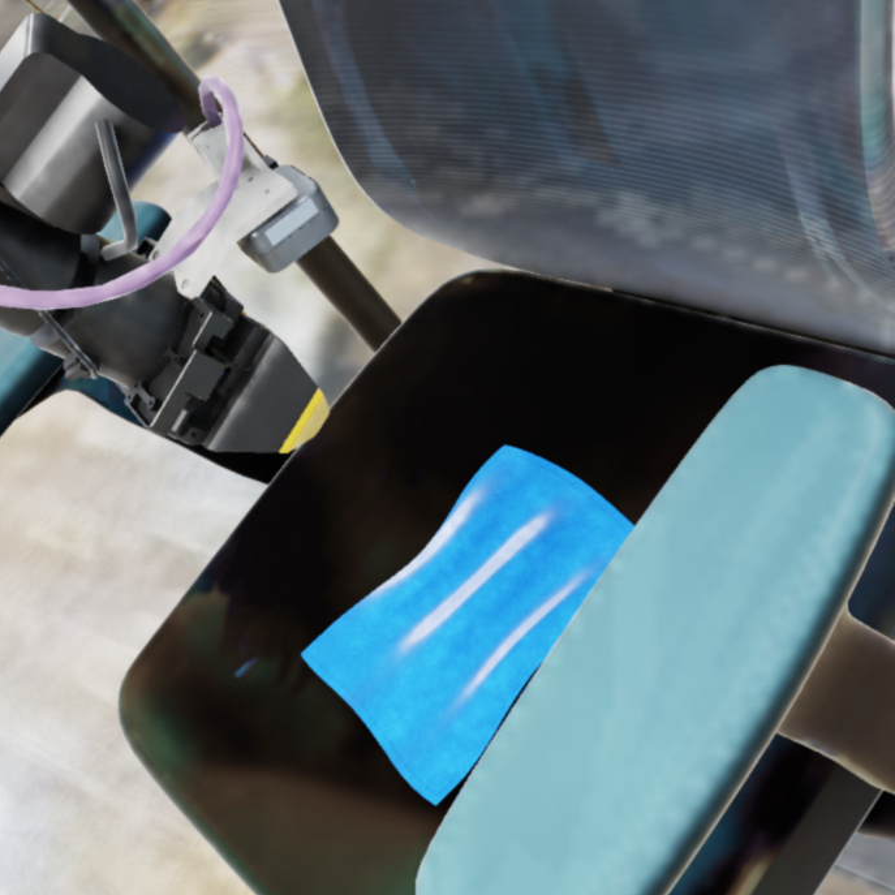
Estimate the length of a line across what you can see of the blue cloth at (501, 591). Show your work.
Real size ≈ 20.0 cm
Endpoints: (369, 729), (597, 492)
Size in pixels = √((597 - 369)² + (729 - 492)²) = 329 px
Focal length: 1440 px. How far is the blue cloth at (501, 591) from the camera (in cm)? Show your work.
Depth = focal length × real size / size in pixels = 1440 × 20.0 / 329 = 87.5 cm
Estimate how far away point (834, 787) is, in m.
0.70
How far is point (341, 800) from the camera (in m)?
0.85
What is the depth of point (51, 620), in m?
2.06
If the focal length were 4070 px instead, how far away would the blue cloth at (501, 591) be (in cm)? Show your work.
Depth = focal length × real size / size in pixels = 4070 × 20.0 / 329 = 247.4 cm
